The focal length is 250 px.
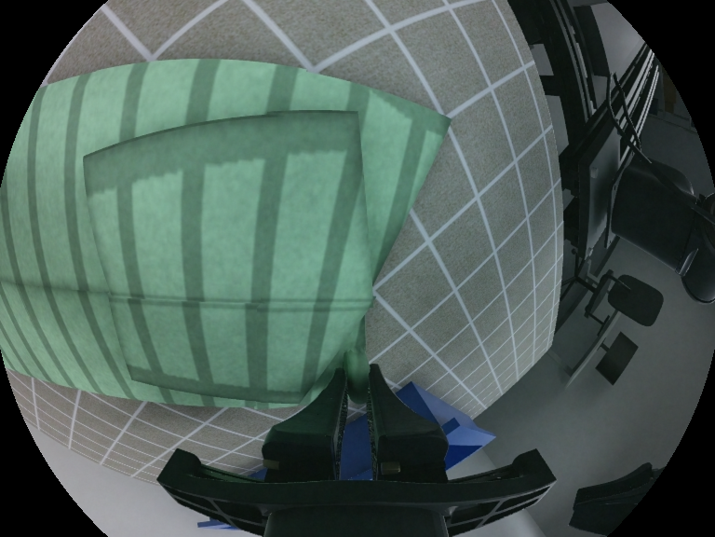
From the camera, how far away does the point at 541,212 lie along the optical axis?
154 millimetres

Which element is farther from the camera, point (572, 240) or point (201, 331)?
point (572, 240)

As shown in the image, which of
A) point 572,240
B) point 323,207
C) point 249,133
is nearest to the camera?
point 249,133

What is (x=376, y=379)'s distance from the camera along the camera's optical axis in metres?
0.117

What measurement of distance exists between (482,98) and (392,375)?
187 mm

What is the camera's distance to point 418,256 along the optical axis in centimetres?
12.9

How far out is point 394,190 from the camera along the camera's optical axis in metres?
0.095

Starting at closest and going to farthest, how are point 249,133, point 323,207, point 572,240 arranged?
1. point 249,133
2. point 323,207
3. point 572,240

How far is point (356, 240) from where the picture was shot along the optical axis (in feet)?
0.310

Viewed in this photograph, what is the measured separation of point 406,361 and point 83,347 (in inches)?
8.15

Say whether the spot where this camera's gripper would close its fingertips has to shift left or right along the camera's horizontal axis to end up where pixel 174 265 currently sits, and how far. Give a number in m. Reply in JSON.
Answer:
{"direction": "left", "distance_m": 0.064}

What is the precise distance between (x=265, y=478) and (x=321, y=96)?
0.431 ft

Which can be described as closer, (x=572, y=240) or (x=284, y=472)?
(x=284, y=472)

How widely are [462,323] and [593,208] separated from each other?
177 mm

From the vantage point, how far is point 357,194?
0.086 m

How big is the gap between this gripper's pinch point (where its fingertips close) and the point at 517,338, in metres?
0.220

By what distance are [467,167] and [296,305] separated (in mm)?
105

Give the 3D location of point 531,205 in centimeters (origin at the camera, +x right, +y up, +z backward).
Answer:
(12.3, 4.5, -14.6)

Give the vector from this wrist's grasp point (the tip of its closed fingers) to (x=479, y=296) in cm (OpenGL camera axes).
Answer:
(9.0, 4.7, -3.1)

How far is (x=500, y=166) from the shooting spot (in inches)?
4.72

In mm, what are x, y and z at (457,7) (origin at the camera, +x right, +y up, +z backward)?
(48, 124, -67)

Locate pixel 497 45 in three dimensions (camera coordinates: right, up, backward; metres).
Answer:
(0.074, 0.118, -0.081)

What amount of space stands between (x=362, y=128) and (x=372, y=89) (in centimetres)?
1.6

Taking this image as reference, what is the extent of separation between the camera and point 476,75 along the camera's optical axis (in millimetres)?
88

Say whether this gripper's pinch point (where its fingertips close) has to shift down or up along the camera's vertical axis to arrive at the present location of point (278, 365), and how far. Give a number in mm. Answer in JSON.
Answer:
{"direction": "up", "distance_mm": 20}

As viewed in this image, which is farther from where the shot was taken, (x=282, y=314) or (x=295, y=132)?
(x=282, y=314)

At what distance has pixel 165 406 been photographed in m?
0.117
